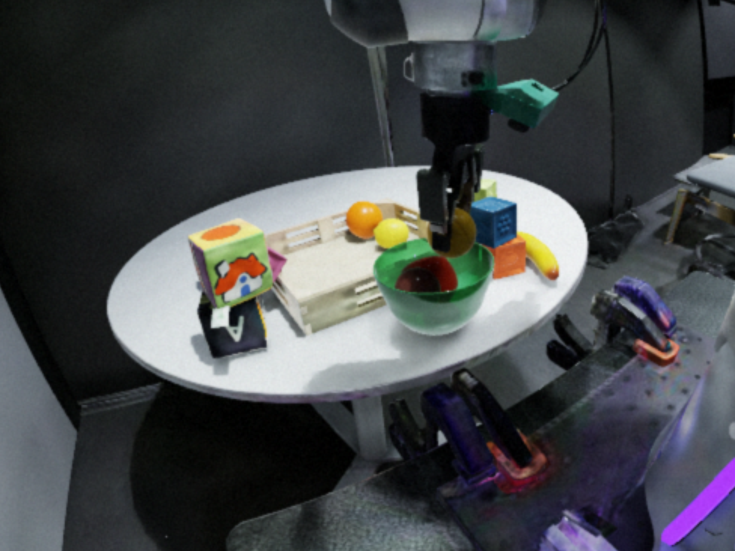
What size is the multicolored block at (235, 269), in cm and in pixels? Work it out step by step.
Actual size ≈ 10.1 cm
Edge pixels: (220, 224), (246, 300)
Size in the image = √((246 − 220)² + (300 − 224)²) = 80 px
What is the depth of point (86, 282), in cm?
140.3
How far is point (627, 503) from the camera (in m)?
0.18
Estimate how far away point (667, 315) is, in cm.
29.6
